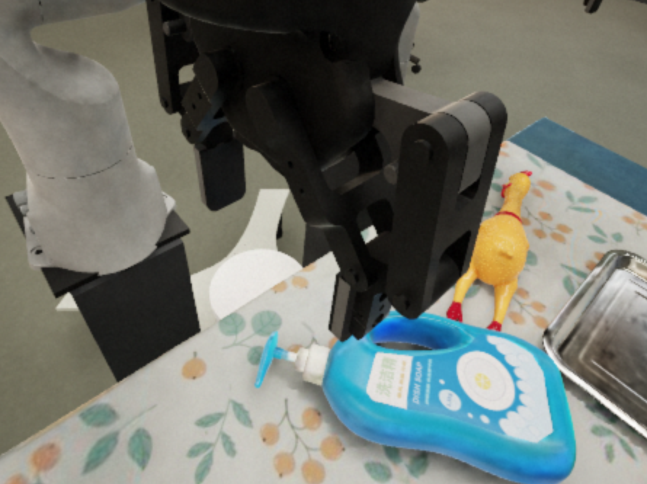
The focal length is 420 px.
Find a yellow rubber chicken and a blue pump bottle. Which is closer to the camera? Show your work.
Yellow rubber chicken: at (487, 265), depth ≈ 52.7 cm
Blue pump bottle: at (455, 397), depth ≈ 37.8 cm
Depths: 37.8 < 52.7
Closer to the camera: blue pump bottle
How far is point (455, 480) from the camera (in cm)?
38.3
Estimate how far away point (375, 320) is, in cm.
15.6
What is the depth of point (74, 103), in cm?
38.7
